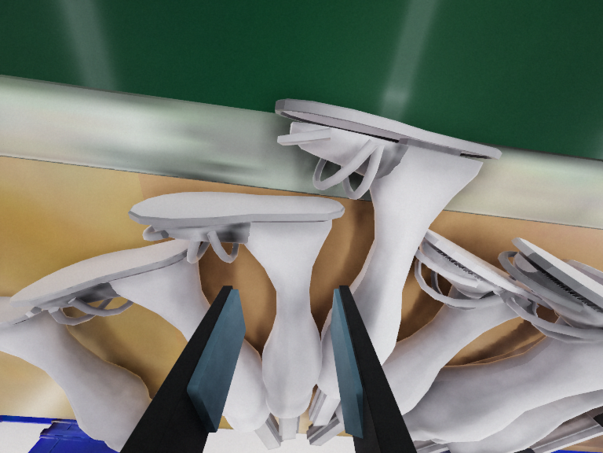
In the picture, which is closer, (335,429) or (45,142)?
(45,142)

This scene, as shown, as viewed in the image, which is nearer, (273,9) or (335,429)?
(273,9)

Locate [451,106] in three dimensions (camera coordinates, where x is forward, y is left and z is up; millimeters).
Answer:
(91, -72, 58)

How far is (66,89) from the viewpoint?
0.274 ft

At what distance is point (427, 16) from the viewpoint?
3.06 inches

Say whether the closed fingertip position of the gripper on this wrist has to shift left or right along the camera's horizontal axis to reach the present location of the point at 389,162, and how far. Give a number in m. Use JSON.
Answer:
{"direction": "right", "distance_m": 0.039}

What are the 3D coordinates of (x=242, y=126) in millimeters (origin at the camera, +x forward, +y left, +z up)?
(89, 28, 47)

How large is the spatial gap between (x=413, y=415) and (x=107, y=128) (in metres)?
0.264

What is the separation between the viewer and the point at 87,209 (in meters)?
0.109

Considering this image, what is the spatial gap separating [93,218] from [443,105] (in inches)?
7.81

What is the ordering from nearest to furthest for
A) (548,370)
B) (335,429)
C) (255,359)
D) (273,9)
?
(273,9) < (548,370) < (255,359) < (335,429)

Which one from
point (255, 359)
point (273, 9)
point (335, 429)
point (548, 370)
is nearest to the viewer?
point (273, 9)

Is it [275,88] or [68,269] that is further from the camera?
[68,269]

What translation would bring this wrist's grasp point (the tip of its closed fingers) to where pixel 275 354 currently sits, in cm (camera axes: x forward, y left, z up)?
(2.6, 0.9, -3.9)

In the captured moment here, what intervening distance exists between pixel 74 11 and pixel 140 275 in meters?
0.115

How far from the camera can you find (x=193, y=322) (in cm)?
11.3

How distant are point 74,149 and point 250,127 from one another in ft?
0.293

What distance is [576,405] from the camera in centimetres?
15.3

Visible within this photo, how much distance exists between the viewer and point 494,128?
95 millimetres

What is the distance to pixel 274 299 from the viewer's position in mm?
138

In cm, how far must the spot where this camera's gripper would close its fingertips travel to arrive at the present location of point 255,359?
8.5

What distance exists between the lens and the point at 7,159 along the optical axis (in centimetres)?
9.7

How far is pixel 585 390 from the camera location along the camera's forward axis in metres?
0.092

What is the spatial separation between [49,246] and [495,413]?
29.3 centimetres

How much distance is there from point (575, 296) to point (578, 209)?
6.8cm

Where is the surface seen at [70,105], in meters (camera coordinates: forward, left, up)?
(0.086, 0.105, 0.055)

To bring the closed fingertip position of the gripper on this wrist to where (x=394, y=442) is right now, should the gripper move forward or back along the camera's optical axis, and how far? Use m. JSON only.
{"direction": "back", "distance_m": 0.050}
